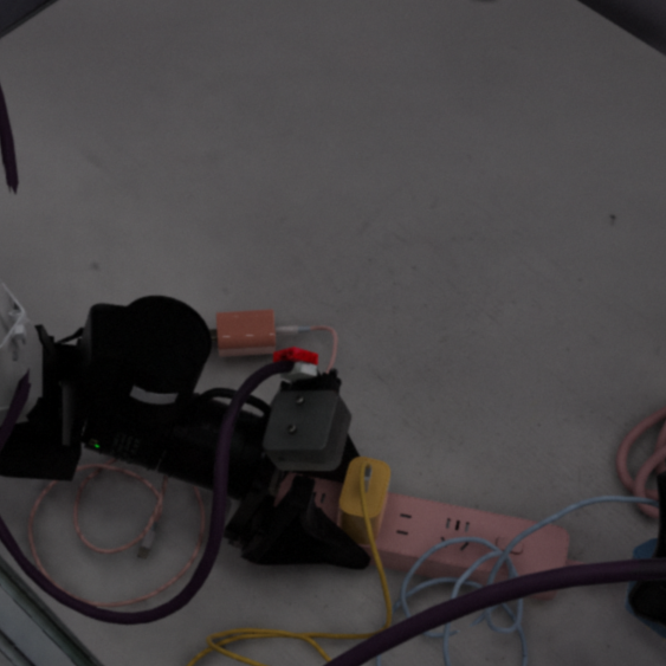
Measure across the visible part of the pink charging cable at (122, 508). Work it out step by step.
Actual size ≈ 6.2 cm
Edge pixels: (75, 499), (160, 516)
Apparent size = √((160 - 75)² + (516 - 499)²) = 87 px
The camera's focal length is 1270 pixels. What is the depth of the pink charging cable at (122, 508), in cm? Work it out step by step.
Depth = focal length · actual size / apparent size = 1270 · 6.2 / 87 = 90.5 cm
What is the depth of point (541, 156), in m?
1.038
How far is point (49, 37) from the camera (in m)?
1.124
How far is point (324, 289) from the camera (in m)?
0.981
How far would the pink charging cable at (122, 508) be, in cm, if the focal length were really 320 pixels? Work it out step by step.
Depth = focal length · actual size / apparent size = 320 · 6.2 / 87 = 22.8 cm
